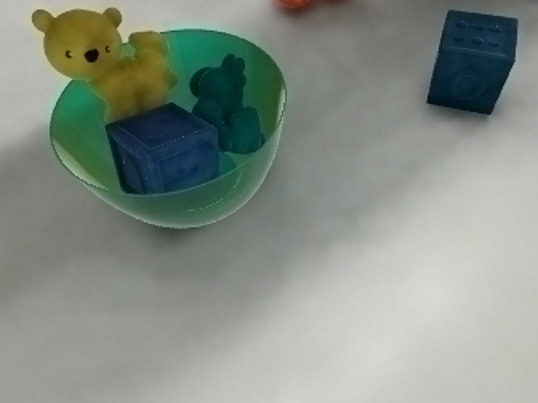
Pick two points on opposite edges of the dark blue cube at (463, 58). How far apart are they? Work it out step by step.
Actual size ≈ 5.5 cm
Opposite edges: (437, 53), (510, 69)
Size in the image = √((510 - 437)² + (69 - 53)²) = 75 px
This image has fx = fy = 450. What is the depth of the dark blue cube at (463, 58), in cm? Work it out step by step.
Distance from the camera = focal length · actual size / size in the image = 450 · 5.5 / 75 = 33.0 cm
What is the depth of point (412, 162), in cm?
35.4
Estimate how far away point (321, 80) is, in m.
0.412
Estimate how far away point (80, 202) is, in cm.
35.1
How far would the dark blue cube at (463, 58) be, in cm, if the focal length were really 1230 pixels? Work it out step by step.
Distance from the camera = focal length · actual size / size in the image = 1230 · 5.5 / 75 = 90.2 cm
